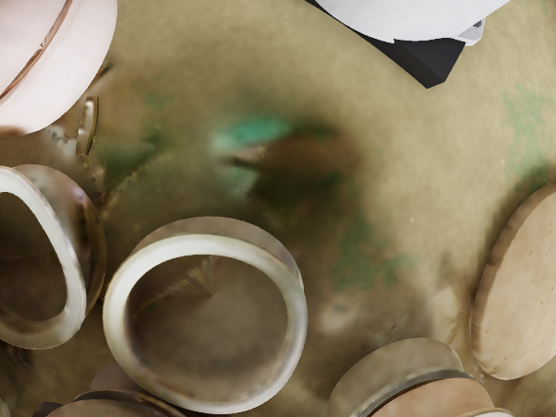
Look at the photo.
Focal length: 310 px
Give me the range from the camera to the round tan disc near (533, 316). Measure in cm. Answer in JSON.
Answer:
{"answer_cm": 23.8}
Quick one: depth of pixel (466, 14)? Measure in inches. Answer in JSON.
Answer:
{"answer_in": 5.9}
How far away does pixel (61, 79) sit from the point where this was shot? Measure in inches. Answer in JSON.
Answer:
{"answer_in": 6.2}
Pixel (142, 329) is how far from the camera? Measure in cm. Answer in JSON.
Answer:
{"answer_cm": 20.2}
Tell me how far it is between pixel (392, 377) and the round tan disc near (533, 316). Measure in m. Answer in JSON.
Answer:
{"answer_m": 0.195}
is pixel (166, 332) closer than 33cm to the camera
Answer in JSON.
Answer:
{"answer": true}
